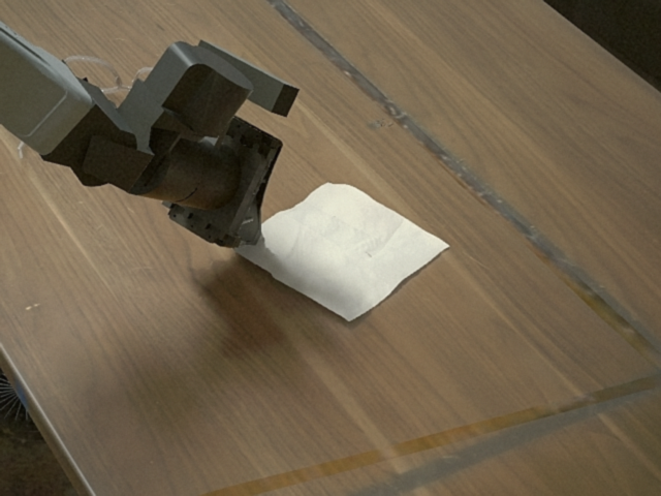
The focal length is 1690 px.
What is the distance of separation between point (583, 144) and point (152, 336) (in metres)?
0.497

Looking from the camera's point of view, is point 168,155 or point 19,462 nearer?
point 168,155

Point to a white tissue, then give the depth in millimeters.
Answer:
(375, 243), 1495 millimeters

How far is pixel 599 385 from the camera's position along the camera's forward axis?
4.485 ft

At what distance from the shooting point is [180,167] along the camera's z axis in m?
1.299

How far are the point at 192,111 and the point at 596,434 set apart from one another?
1.321 ft

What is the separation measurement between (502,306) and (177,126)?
0.341 m

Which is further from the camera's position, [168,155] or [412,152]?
[412,152]

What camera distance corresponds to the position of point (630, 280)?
1476mm

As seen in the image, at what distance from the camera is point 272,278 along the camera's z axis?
4.771 ft

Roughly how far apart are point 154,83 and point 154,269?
227 mm

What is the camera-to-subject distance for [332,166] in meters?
1.589

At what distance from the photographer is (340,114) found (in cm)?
165.9

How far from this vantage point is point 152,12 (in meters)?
1.794

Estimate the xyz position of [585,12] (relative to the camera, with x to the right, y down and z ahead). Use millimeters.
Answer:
(275, -253, 1820)

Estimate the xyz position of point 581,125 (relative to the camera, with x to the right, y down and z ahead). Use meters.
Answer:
(0.248, -0.121, 1.664)

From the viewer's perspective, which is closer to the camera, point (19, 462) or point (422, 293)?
point (422, 293)

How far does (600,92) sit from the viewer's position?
5.622 ft
